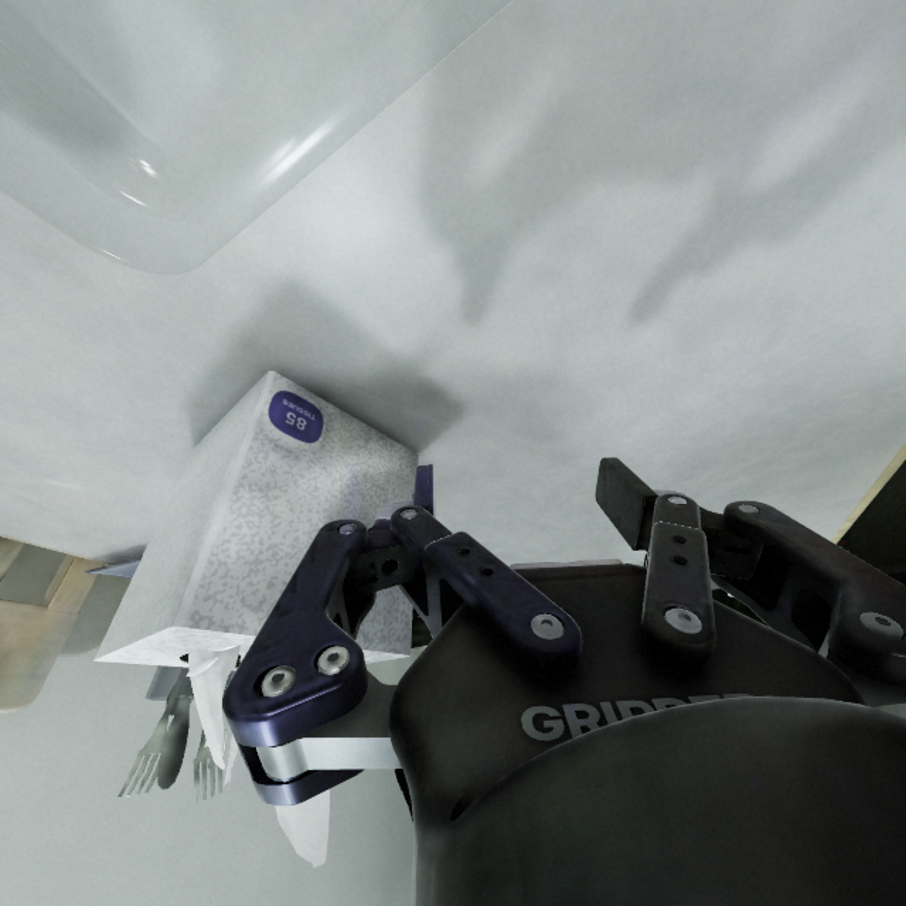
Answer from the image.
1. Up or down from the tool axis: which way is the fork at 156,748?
down
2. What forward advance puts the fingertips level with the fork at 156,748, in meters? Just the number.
0.072
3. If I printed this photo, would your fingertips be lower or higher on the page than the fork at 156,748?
higher
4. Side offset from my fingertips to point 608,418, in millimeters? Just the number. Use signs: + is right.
+78
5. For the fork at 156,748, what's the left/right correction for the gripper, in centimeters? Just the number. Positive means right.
-28.5
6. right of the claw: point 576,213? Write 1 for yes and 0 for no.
1
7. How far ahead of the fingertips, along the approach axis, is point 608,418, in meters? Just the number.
0.079
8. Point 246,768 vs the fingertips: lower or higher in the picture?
lower
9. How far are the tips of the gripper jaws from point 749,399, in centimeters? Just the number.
17.5
